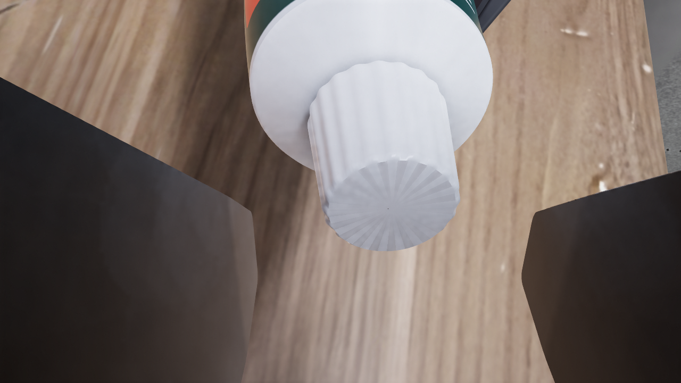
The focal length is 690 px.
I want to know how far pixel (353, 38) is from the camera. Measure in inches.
About 3.2 inches.
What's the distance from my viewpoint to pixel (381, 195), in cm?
7.5 centimeters from the camera.
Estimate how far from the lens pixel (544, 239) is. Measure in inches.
Its depth is about 3.3 inches.
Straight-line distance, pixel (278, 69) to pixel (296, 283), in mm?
About 150 millimeters apart.
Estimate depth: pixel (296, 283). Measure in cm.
Looks like 22.8 centimeters.
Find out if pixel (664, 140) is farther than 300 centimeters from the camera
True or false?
False
